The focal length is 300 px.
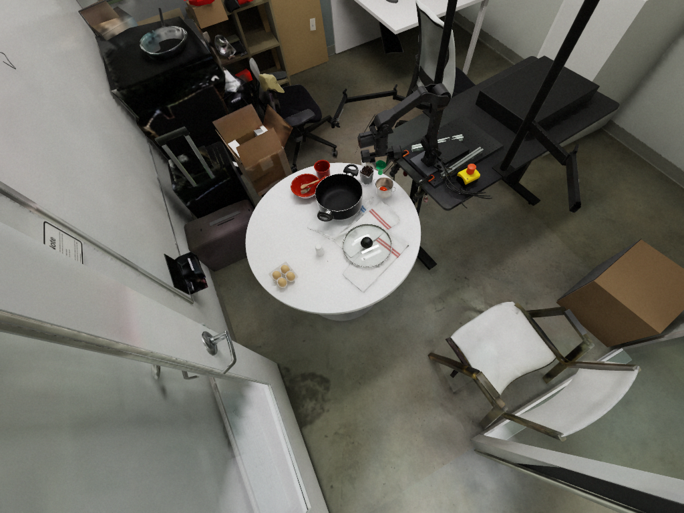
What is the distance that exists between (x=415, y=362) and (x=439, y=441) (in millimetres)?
435

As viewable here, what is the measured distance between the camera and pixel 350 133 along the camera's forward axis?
2850 millimetres

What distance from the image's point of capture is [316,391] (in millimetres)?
1865

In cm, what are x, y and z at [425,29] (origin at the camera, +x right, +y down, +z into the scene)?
(53.8, -145.8, 193.6)

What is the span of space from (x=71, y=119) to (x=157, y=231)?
582 millimetres

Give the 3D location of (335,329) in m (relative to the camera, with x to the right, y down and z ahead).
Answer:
(-0.043, 0.491, 2.028)

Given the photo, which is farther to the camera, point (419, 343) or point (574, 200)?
point (419, 343)

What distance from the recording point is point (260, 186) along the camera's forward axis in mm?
1921

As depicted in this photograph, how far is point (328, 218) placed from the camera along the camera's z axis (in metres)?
1.455

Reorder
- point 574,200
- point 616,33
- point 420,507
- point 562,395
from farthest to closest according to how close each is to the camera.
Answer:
point 616,33 → point 420,507 → point 562,395 → point 574,200

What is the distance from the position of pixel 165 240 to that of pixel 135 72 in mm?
1174

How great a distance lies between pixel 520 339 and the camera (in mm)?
1558

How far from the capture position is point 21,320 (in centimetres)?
46.1

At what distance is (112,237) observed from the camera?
1.165 m

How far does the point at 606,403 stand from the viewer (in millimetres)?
1112

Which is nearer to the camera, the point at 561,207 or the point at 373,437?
the point at 373,437

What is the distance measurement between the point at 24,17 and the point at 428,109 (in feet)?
6.332
